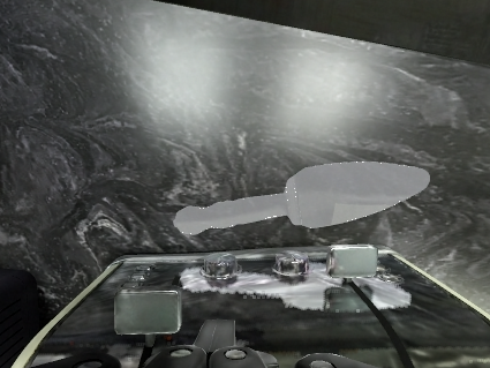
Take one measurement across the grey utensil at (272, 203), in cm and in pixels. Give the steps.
Real size ≈ 23.9 cm
Edge pixels: (173, 220), (429, 177)
Size in the image = √((429 − 173)² + (220 − 177)²) = 260 px
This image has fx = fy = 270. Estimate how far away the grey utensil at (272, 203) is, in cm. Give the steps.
Distance from the camera = focal length × real size ÷ size in the image = 270 × 23.9 ÷ 260 = 24.8 cm
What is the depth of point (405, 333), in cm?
13.9
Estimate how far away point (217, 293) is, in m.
0.18
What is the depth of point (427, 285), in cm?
18.3
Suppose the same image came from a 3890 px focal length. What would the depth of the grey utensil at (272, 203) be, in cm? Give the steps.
Distance from the camera = focal length × real size ÷ size in the image = 3890 × 23.9 ÷ 260 = 357.6 cm
